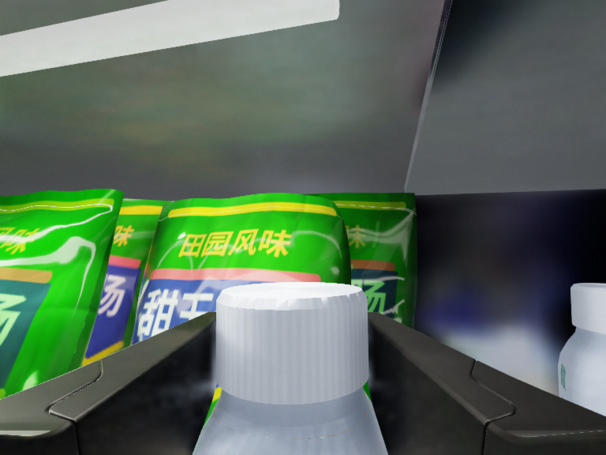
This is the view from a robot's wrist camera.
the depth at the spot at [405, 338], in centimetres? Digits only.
6.6
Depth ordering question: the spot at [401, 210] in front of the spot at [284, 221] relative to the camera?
No.
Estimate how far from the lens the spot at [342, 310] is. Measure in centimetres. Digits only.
6.9
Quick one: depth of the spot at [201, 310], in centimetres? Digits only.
14.7
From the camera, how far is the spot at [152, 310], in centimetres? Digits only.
15.8
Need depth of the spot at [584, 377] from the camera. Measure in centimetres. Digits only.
15.0
